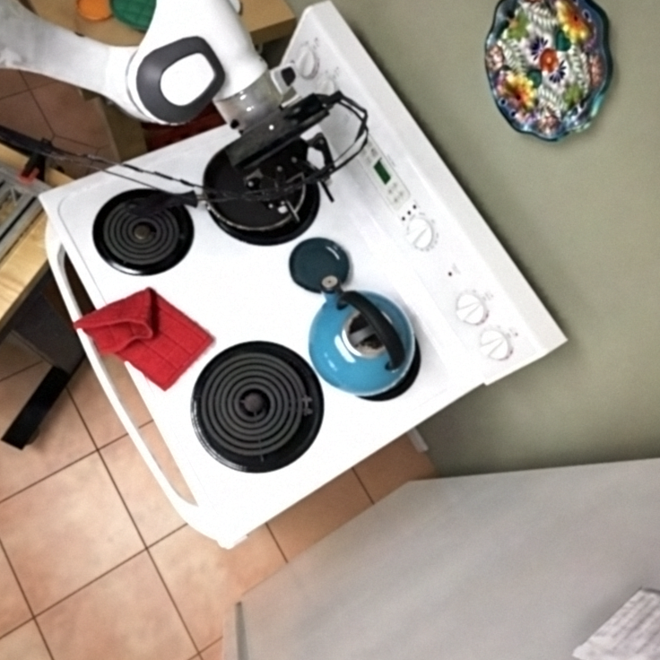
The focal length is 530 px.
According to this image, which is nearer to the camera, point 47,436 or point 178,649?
point 178,649

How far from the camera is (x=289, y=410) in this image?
1.002 metres

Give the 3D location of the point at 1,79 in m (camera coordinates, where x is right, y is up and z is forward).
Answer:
(-1.306, 0.996, 2.112)

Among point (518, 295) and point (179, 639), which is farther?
point (179, 639)

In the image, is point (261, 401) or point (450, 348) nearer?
point (261, 401)

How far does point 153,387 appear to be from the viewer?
973 mm

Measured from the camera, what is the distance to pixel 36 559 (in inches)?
65.04

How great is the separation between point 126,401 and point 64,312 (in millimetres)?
395

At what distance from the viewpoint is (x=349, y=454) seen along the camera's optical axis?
99.2 centimetres

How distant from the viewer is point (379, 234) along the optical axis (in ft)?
3.735

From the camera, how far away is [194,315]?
1026 millimetres

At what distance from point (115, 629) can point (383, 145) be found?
1604 millimetres

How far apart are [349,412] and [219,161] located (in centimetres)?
57.9

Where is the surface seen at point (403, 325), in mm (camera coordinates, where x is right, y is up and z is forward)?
(134, 9, 967)

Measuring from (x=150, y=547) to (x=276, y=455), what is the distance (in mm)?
990

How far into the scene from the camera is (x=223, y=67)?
0.675 metres

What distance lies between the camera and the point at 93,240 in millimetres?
1033
